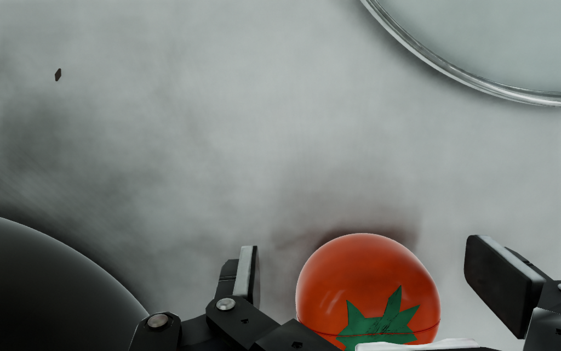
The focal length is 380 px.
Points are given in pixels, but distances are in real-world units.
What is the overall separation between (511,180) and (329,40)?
105mm

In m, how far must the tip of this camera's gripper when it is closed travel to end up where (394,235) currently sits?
0.023

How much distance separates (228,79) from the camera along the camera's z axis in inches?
6.19

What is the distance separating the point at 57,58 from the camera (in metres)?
0.154

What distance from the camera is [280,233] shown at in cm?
17.7

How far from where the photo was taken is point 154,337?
98 millimetres

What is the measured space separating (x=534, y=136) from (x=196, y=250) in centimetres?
16.2

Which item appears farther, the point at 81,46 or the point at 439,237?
the point at 439,237

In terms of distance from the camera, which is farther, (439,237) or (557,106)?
(439,237)

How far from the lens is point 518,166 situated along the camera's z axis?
17.0cm

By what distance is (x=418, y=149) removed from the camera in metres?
0.167

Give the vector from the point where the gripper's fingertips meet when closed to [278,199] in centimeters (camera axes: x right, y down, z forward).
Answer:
(-3.5, -2.0, 0.5)

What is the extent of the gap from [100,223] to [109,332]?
5.2 cm

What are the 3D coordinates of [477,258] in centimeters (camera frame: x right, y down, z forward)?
(7.6, 3.2, 14.5)

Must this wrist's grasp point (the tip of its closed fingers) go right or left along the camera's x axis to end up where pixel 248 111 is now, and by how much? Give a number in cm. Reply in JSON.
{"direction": "left", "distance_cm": 4.7}

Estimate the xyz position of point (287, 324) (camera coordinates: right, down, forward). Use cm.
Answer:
(0.2, 3.7, 9.3)

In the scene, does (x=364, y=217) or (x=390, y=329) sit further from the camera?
(x=364, y=217)

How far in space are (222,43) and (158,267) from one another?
108 mm

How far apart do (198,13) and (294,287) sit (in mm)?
130

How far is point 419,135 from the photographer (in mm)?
165

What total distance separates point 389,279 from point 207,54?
11.4 cm

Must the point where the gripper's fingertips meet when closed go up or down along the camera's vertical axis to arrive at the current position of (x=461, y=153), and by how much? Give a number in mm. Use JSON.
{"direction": "up", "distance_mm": 41}

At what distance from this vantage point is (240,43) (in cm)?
15.3

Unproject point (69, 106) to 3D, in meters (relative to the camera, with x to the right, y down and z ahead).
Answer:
(-0.089, -0.029, 0.159)

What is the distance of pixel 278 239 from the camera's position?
0.584ft
